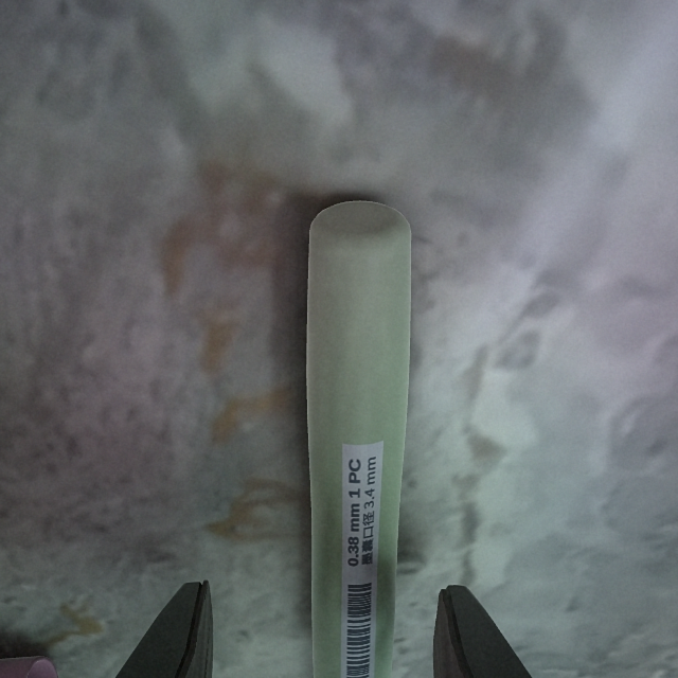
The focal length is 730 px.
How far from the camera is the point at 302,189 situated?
0.074 m

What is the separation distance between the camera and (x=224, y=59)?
67mm

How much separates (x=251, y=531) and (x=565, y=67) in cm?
7.3

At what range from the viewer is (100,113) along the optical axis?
69mm

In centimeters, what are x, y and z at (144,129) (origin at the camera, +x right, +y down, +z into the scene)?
(-1.9, -2.0, 7.0)

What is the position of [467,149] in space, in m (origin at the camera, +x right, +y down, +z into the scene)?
(0.013, -0.019, 0.072)

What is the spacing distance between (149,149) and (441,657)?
0.071 meters

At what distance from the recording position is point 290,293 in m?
0.082

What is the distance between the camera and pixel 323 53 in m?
0.067

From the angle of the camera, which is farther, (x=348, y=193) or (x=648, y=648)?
(x=648, y=648)

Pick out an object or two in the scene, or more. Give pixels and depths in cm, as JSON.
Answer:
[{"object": "pale green pen", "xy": [348, 611], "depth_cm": 9.6}]

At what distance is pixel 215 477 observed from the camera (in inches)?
3.86

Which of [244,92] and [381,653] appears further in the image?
[381,653]

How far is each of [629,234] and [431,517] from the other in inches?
1.89

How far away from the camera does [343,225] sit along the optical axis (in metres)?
0.068

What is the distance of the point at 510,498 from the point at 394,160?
5.3 cm

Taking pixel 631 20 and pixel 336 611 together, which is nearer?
pixel 631 20

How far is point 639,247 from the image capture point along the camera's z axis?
0.259ft
